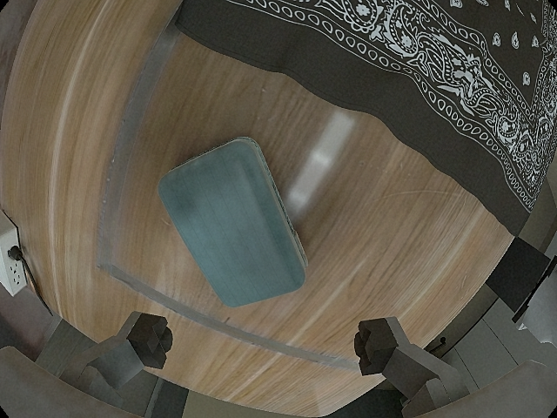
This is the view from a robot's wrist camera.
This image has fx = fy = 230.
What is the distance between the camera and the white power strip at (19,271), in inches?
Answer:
approximately 8.6 inches
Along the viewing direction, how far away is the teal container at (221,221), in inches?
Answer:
approximately 5.7 inches
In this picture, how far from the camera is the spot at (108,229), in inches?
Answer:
approximately 8.0 inches
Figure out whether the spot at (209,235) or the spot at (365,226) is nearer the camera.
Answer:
the spot at (209,235)
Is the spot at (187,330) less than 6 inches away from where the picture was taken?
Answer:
no
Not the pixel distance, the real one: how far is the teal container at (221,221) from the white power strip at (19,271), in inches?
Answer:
approximately 17.1 inches
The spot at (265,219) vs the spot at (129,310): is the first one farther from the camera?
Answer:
no
